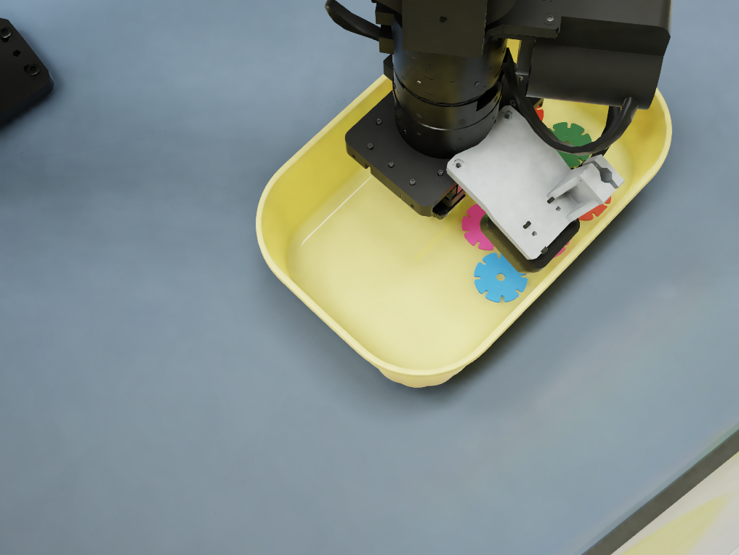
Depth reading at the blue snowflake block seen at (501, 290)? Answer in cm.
65.7 centimetres

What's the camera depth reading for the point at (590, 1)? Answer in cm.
46.4 centimetres

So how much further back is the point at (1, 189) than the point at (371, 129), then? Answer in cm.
11.4 centimetres

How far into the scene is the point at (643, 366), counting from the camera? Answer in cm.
64.1 centimetres

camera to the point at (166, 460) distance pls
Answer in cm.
63.0 centimetres

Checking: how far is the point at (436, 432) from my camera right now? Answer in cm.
63.0 centimetres

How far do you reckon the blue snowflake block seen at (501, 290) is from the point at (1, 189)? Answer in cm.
33.7 centimetres

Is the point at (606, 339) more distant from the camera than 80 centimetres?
no

